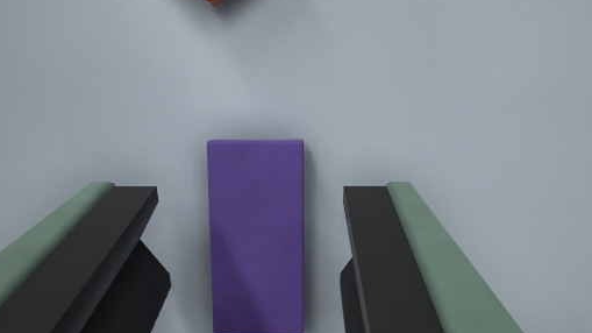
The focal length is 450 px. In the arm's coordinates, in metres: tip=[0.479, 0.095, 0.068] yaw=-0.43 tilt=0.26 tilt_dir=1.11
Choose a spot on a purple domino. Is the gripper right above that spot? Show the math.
Purple domino: pixel (241, 284)
Where the gripper would land: (260, 219)
Offset right in the picture ≈ -0.005 m
Offset up in the picture ≈ -0.014 m
Picture right, in the arm's axes = (cos(yaw), sin(yaw)) = (cos(-0.43), sin(-0.43)) = (0.909, -0.417)
Picture up, in the arm's axes = (-sin(yaw), cos(yaw)) = (0.417, 0.909)
Move = offset right × picture right + offset up × picture up = -0.005 × (0.909, -0.417) + (-0.014) × (0.417, 0.909) = (-0.010, -0.011) m
New position = tip + move = (0.479, 0.095) + (-0.010, -0.011) = (0.469, 0.084) m
Distance to move = √((-0.010)² + (-0.011)²) = 0.015 m
Lined up (within 0.02 m)? 0.015 < 0.02, so yes
